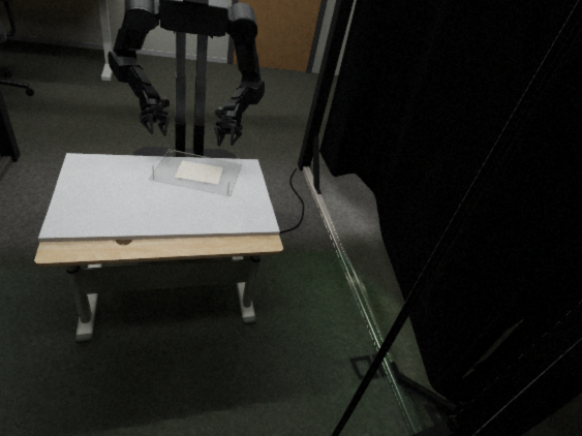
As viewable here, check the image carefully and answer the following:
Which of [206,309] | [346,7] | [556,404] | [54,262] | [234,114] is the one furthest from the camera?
[346,7]

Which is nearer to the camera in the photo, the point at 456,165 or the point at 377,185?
the point at 456,165

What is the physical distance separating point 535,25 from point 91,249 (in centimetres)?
156.6

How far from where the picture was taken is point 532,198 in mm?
1146

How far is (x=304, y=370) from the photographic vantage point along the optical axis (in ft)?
5.671

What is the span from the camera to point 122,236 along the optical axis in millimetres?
1337

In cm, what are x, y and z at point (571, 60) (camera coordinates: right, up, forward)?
(75.0, 42.2, 101.9)

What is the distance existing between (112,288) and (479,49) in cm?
169.1

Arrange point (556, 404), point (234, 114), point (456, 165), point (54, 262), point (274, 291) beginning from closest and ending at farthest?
point (556, 404), point (54, 262), point (456, 165), point (234, 114), point (274, 291)

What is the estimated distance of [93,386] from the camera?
4.978ft

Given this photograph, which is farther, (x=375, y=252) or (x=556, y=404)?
(x=375, y=252)

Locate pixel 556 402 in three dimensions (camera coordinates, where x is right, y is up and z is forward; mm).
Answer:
(766, -532, 1100)

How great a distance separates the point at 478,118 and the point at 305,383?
4.215 ft

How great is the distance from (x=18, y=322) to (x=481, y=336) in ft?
6.082

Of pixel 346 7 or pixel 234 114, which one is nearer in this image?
pixel 234 114

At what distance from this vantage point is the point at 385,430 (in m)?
1.594

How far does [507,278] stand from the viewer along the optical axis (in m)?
1.249

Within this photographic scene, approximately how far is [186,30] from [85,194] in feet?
2.506

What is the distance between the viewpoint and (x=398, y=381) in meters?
1.706

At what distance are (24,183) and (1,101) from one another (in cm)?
46.7

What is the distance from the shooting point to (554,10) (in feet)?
3.573

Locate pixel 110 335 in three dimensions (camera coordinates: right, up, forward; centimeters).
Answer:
(-78.3, -50.8, 168.8)

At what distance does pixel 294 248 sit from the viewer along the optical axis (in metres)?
2.303
